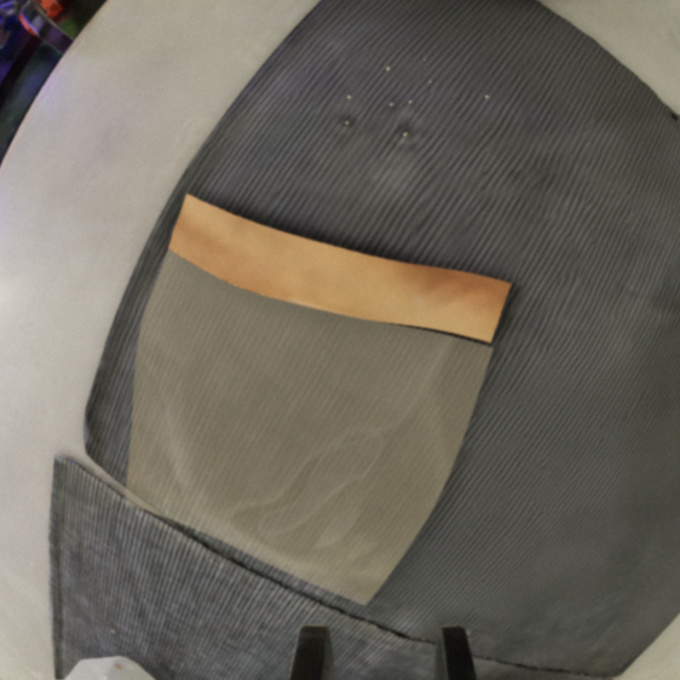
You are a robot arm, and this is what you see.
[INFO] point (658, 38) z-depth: 130mm
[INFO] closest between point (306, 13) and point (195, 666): point (306, 13)
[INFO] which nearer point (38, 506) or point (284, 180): point (284, 180)
